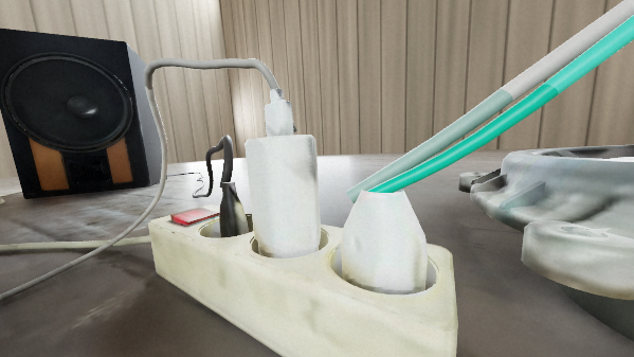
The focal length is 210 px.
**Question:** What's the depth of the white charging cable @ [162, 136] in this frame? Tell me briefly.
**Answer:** The camera is 15.0 centimetres from the white charging cable @ [162, 136].

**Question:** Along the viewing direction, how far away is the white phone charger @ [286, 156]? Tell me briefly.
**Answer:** I'd say 8.4 centimetres.

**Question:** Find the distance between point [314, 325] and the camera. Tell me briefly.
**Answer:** Approximately 7.3 centimetres.

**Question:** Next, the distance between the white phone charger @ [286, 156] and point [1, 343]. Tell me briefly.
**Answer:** approx 16.6 centimetres

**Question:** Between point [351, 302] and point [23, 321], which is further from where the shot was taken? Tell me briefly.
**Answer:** Point [23, 321] sits farther back.

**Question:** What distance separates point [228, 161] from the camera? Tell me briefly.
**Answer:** Maybe 12.5 centimetres.

